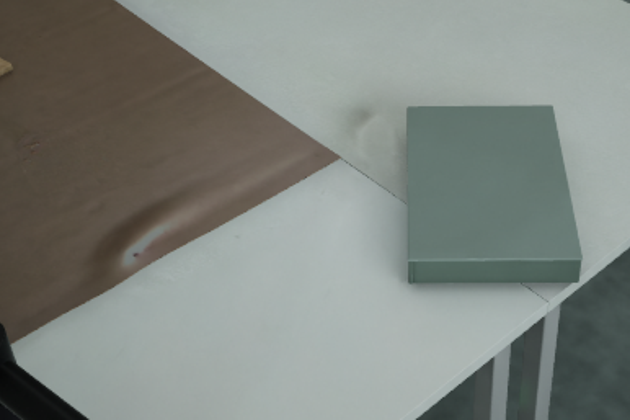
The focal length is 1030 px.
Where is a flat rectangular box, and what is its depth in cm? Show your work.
Position in the image: (511, 227)
Edge pixels: (408, 195), (569, 193)
Apparent span = sqrt((569 - 408)^2 + (195 - 193)^2) = 161 px
Real span ≈ 25.9 cm
Distance = focal length * real span / apparent span = 1030 * 25.9 / 161 = 165.7 cm
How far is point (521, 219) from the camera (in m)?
1.608
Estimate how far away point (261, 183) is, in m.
1.776
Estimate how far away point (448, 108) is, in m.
1.848
